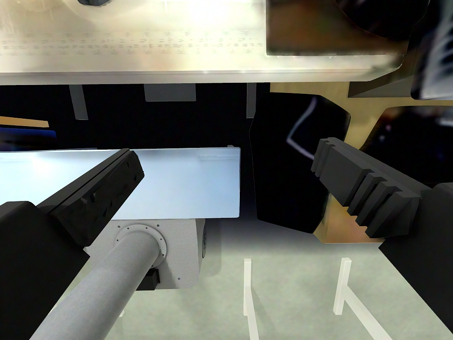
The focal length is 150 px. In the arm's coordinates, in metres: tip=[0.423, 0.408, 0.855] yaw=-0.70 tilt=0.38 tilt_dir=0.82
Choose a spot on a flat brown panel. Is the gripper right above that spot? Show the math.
Flat brown panel: at (289, 36)
Where the gripper would land: (226, 141)
Gap right in the picture ~ 0.088 m
Gap up in the picture ~ 0.133 m
Picture right, in the arm's axes = (cos(yaw), sin(yaw)) = (cos(-0.70), sin(-0.70)) = (0.765, -0.644)
Picture up, in the arm's axes = (-sin(yaw), cos(yaw)) = (0.644, 0.765)
Move = gap right * picture right + gap up * picture up = 0.088 * (0.765, -0.644) + 0.133 * (0.644, 0.765) = (0.153, 0.045) m
Target = tip + move = (0.423, 0.408) + (0.153, 0.045) = (0.576, 0.453) m
Distance to move = sqrt(0.153**2 + 0.045**2) = 0.159 m
Lined up (within 0.02 m)? 0.159 >= 0.02, so no
